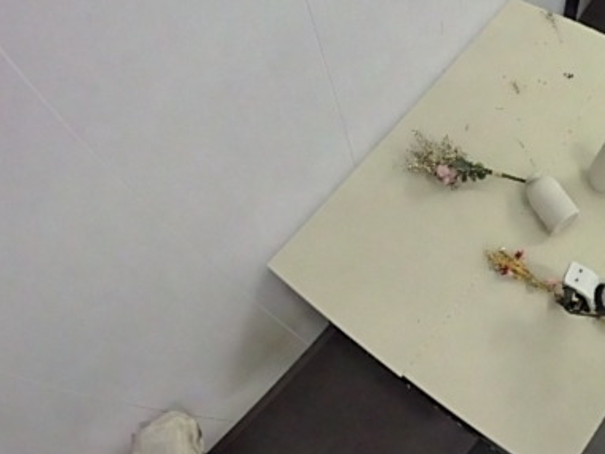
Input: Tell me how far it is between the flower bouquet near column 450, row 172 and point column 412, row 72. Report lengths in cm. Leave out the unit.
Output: 29.2
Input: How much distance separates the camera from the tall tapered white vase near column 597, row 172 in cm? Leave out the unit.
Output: 82.5
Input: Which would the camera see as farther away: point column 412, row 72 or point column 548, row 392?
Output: point column 412, row 72
